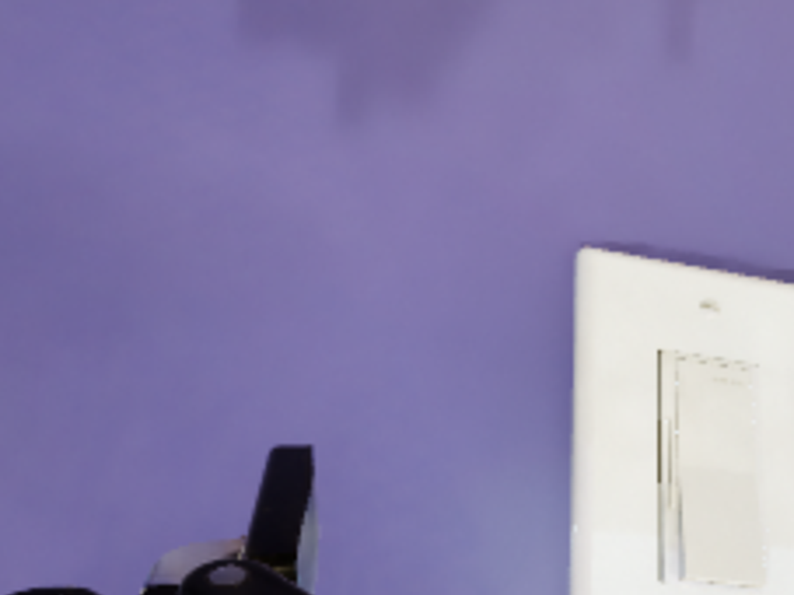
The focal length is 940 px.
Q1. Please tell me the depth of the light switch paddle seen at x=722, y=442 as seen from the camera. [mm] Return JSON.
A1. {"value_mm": 263}

